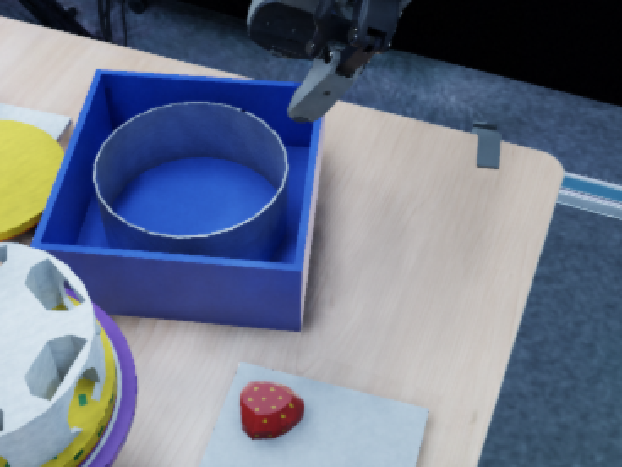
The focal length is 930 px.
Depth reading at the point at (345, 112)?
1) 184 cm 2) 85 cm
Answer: 2
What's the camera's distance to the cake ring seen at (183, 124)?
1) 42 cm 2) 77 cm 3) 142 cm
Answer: 2
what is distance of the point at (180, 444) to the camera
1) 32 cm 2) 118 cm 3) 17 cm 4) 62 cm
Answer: 4
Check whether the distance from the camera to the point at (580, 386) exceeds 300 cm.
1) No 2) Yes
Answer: 1
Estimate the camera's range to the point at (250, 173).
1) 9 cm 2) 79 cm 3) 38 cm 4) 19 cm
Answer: 2
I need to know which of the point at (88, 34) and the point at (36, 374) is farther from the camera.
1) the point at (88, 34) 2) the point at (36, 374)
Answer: 1
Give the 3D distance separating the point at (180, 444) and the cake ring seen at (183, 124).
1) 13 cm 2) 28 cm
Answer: 2
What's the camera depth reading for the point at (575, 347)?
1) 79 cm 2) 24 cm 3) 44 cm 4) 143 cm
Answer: 4
